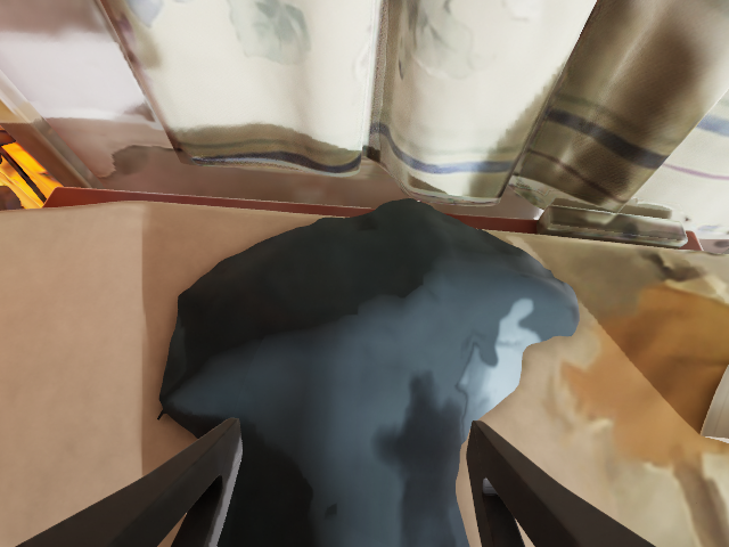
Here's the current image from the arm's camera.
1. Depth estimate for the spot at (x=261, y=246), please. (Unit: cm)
33.1 cm
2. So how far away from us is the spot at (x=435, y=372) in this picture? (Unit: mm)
232 mm
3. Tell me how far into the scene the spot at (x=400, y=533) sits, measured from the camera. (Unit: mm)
188 mm
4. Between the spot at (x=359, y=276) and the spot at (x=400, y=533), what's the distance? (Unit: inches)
5.8 in
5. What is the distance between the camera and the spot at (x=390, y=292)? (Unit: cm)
23.8 cm
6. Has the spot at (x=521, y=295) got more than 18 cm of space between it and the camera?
Yep
